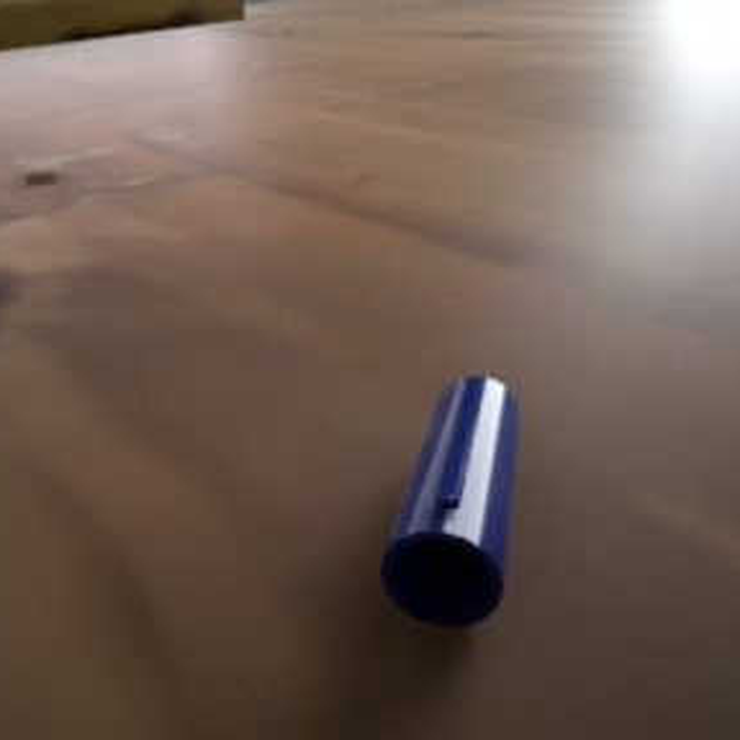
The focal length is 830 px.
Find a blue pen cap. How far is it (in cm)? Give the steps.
Pixel: (445, 589)
Endpoints: (406, 490), (511, 511)
Size in the image = √((511 − 406)² + (511 − 490)²) = 107 px
Actual size ≈ 1.4 cm
Depth = focal length × actual size / size in the image = 830 × 1.4 / 107 = 10.9 cm
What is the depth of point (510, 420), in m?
0.12
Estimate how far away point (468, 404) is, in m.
0.12
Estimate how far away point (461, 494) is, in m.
0.10
